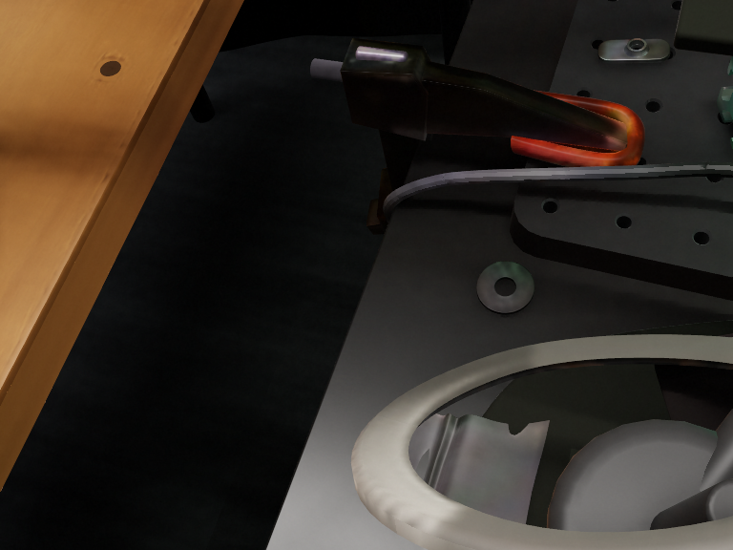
* **measured distance the slot nut near (623, 56) to the surface at (318, 243) (cm):** 102
* **camera range to the washer near (491, 278) (cm):** 30
* **larger camera distance the surface at (224, 350) or the surface at (661, 183):** surface at (224, 350)
* **sensor-to-slot nut near (623, 56) distance (cm):** 32
* **camera-to-surface at (159, 18) distance (cm):** 37
* **closest to lens, the surface at (541, 4) or the surface at (353, 430):** surface at (353, 430)
* **the surface at (318, 243) z distance from camera (cm):** 132
